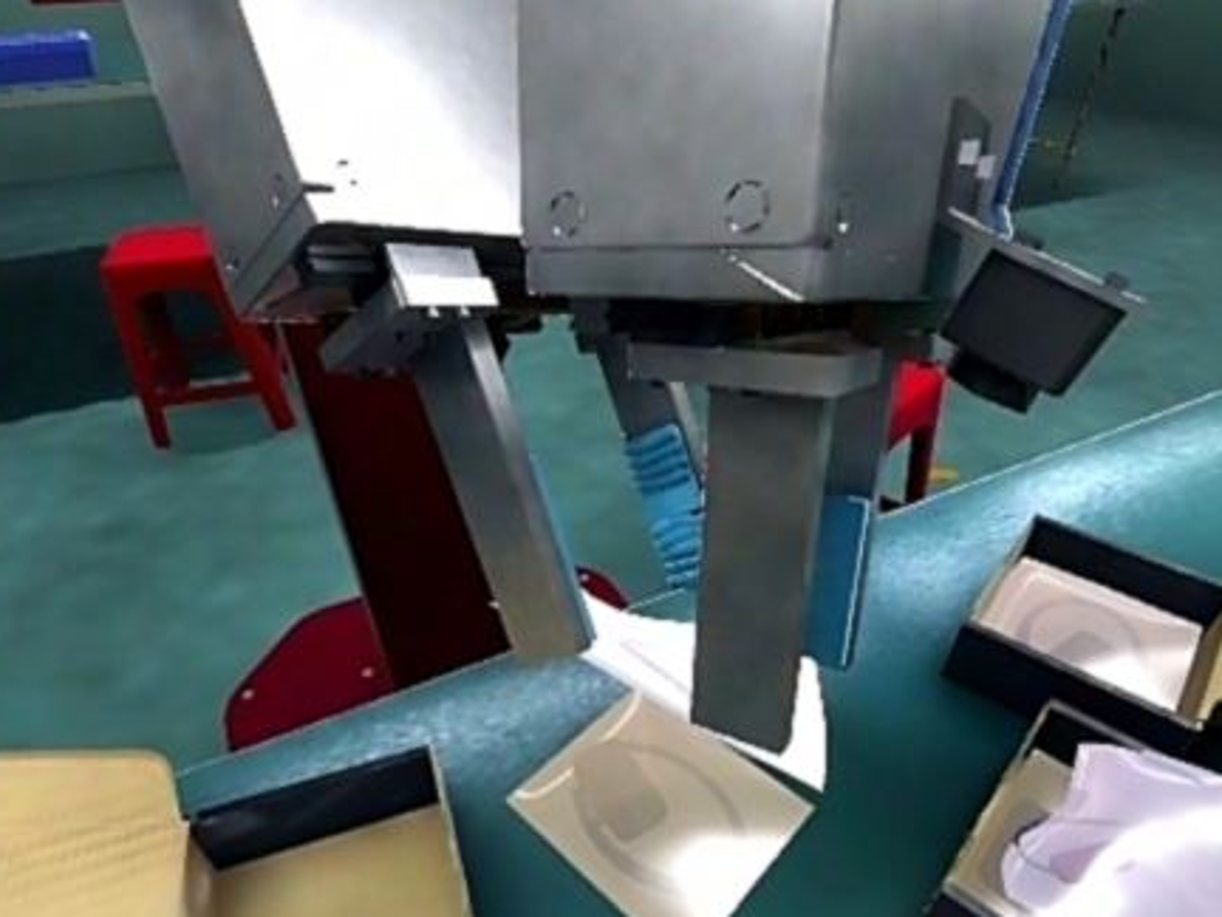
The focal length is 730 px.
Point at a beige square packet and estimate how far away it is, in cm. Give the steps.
Location: (649, 830)
Endpoints: (571, 742), (750, 888)
Size in pixels = sqrt((750 - 571)**2 + (888 - 742)**2) = 231 px
Real size ~ 8.9 cm
Distance from the camera = focal length * real size / size in pixels = 730 * 8.9 / 231 = 28.1 cm
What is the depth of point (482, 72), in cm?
16.9
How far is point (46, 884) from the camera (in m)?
0.223
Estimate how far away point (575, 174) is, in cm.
9.8
